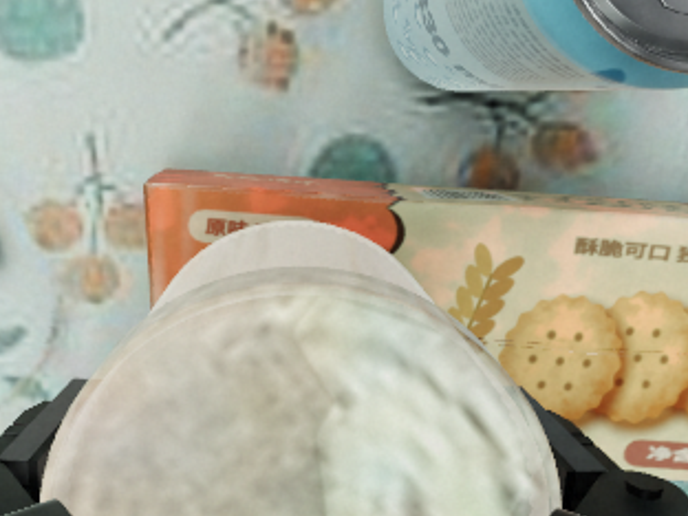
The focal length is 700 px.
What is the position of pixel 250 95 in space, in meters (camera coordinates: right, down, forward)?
(-0.033, -0.057, 0.246)

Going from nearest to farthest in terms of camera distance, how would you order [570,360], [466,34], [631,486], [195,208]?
[631,486] → [466,34] → [195,208] → [570,360]

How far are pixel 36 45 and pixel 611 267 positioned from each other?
20.4cm

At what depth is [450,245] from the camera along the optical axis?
22.0 centimetres

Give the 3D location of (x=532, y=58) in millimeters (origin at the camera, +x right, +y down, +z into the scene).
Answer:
(35, -37, 134)

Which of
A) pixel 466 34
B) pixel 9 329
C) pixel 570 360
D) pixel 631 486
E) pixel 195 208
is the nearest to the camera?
pixel 631 486

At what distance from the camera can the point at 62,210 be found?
248mm

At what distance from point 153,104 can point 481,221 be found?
120 millimetres

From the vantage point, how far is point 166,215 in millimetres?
208

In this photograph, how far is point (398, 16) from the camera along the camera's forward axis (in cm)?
21.3

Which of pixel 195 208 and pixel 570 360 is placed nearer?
pixel 195 208

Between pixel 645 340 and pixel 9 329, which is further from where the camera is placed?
pixel 9 329

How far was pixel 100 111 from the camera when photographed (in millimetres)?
242

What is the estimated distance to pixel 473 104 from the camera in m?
0.256

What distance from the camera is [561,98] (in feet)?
0.848

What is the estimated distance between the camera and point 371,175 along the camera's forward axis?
258 mm

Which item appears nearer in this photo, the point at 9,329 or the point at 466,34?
the point at 466,34

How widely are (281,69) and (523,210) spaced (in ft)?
0.314

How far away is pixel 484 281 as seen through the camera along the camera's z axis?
0.735 ft

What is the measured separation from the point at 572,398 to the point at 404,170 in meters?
0.096

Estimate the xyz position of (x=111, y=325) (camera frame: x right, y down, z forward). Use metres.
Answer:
(-0.089, 0.026, 0.260)

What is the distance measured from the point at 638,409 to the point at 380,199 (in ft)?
0.363

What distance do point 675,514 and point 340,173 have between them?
0.177 m
